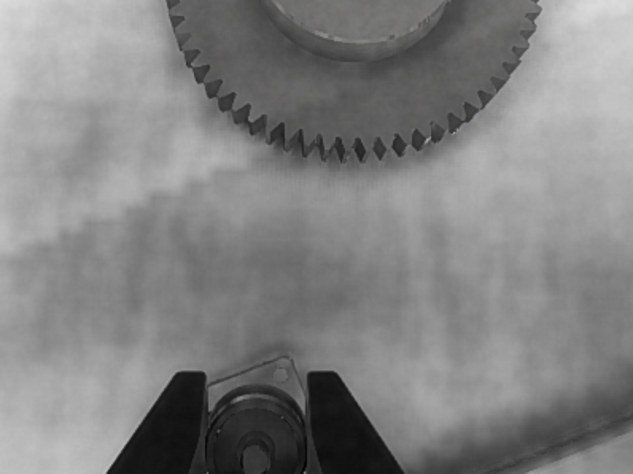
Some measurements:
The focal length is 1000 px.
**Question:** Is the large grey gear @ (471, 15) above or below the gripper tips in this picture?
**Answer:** above

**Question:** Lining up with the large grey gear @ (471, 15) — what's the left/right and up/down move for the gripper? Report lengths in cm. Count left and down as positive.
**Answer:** (-3.6, -3.5)

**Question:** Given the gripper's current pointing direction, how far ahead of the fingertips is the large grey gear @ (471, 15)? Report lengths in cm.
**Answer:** 5.1

